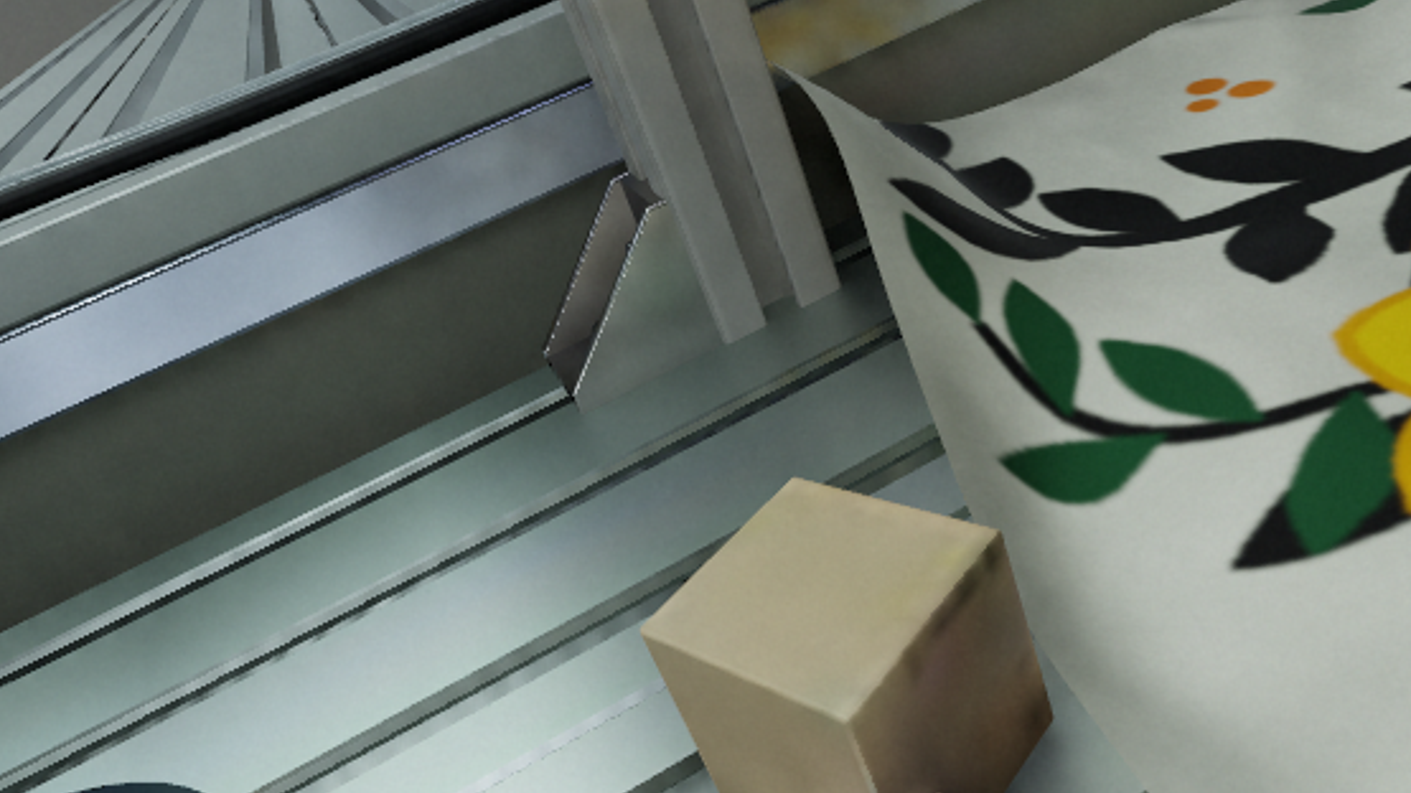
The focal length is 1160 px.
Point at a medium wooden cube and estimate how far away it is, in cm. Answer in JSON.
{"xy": [924, 662], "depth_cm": 11.6}
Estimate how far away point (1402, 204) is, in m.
0.206
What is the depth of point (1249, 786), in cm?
12.0
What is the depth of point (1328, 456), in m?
0.154
